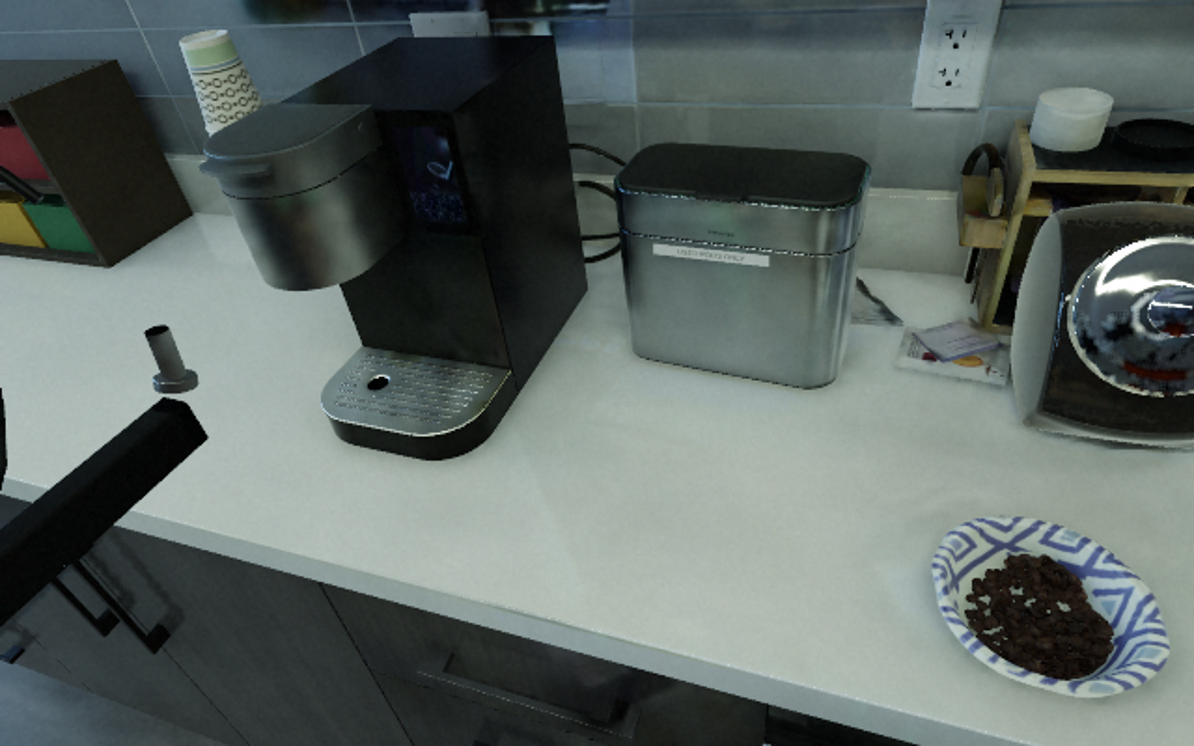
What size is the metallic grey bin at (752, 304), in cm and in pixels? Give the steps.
Actual size ≈ 24.0 cm
Edges: (619, 242), (856, 275)
Size in the image = √((856 - 619)² + (275 - 242)²) = 239 px
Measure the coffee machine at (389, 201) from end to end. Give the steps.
Actual size ≈ 33.0 cm
Edges: (370, 52), (410, 354)
Size in the image = √((410 - 370)² + (354 - 52)²) = 305 px
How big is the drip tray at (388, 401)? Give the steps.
Actual size ≈ 20.7 cm
Edges: (320, 392), (501, 420)
Size in the image = √((501 - 320)² + (420 - 392)²) = 183 px
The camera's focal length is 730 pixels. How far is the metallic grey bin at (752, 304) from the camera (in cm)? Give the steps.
Distance from the camera = focal length · actual size / size in the image = 730 · 24.0 / 239 = 73.3 cm
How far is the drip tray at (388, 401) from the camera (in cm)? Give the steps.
Distance from the camera = focal length · actual size / size in the image = 730 · 20.7 / 183 = 82.6 cm
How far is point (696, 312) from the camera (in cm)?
78.4
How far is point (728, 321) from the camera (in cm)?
77.5
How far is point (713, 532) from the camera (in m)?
0.656
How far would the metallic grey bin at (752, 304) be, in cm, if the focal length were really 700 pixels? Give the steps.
Distance from the camera = focal length · actual size / size in the image = 700 · 24.0 / 239 = 70.3 cm
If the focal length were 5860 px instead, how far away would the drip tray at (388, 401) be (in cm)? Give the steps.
Distance from the camera = focal length · actual size / size in the image = 5860 · 20.7 / 183 = 662.9 cm
